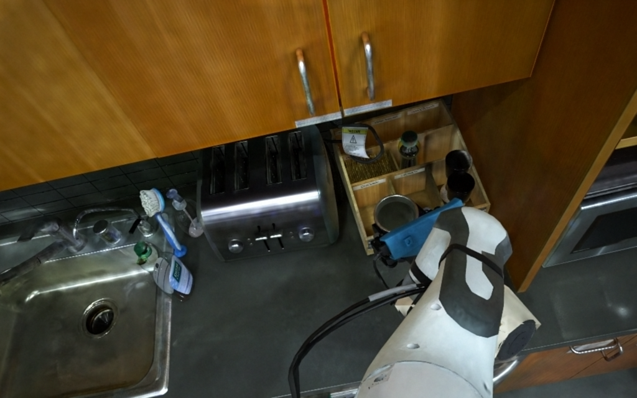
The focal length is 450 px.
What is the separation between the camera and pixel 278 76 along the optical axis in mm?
627

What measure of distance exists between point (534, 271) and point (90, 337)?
1.127 meters

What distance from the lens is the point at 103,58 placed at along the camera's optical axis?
563mm

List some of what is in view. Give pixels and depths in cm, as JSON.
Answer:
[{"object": "faucet", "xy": [71, 243], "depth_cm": 119.6}, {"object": "green capped jar", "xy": [410, 142], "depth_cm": 102.8}, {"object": "power cord", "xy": [355, 148], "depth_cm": 103.9}]

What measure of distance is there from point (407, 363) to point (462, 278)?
0.355ft

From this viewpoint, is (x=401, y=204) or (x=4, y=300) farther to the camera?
(x=4, y=300)

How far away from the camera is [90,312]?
4.204 feet

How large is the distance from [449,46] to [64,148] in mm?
588

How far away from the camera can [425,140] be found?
1118 millimetres

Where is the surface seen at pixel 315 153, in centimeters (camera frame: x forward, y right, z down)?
(101.4, -0.8, -10.1)

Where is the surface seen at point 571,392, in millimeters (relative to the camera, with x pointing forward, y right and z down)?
(1622, 912, 695)

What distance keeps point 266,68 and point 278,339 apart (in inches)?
25.13

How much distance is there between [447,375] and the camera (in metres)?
0.338

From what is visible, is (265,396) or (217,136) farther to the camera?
(265,396)

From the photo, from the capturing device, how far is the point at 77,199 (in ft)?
4.190

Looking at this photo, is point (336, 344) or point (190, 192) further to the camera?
point (190, 192)

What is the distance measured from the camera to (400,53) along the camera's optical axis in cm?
62.8

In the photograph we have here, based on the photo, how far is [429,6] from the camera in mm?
573
